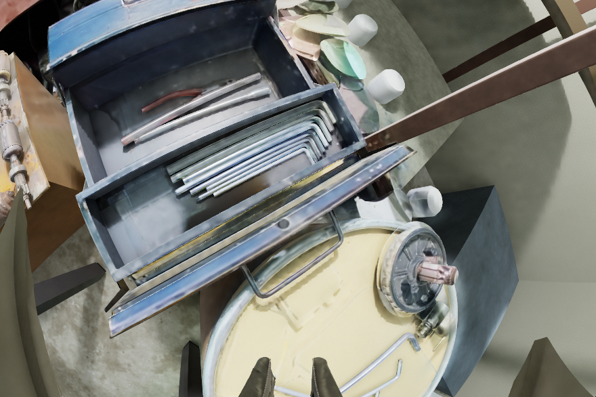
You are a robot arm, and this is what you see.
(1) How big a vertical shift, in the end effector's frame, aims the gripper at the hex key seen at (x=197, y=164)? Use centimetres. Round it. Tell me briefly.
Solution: About 4 centimeters up.
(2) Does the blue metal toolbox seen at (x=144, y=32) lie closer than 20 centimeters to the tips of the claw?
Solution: No.
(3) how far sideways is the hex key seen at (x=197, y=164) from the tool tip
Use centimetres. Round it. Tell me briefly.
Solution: Something like 12 centimeters to the left.
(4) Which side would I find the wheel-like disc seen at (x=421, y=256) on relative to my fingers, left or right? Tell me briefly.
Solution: That's right.
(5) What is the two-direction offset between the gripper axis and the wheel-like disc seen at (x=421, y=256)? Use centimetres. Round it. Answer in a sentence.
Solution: It's 16 centimeters to the right and 7 centimeters down in the gripper's frame.
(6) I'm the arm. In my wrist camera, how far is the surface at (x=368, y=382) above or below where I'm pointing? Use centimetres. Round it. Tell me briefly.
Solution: Nudge it 24 centimeters down.
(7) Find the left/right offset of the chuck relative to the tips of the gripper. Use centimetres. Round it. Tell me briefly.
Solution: Roughly 19 centimeters to the right for the chuck.
